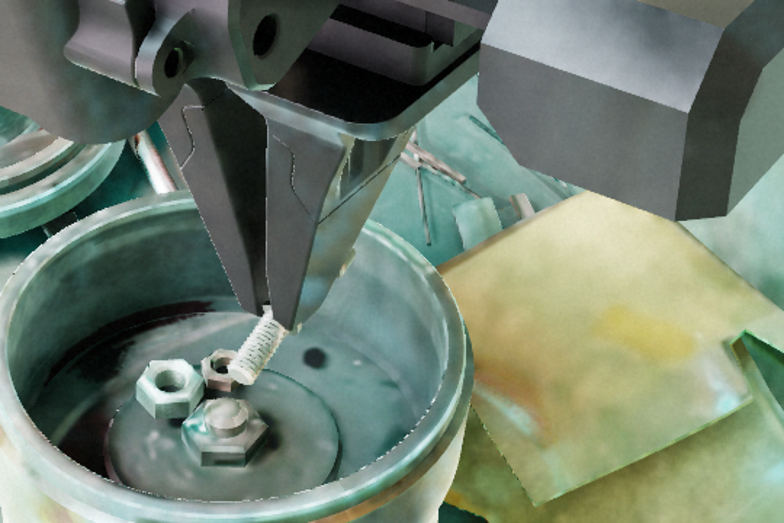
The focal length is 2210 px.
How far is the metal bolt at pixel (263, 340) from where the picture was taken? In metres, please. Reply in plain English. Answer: The distance between the lens and the metal bolt at pixel (263, 340) is 0.408 m.
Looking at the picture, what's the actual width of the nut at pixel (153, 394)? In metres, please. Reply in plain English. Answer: The breadth of the nut at pixel (153, 394) is about 0.014 m.
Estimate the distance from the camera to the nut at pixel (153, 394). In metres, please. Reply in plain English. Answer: The nut at pixel (153, 394) appears at a camera distance of 0.457 m.
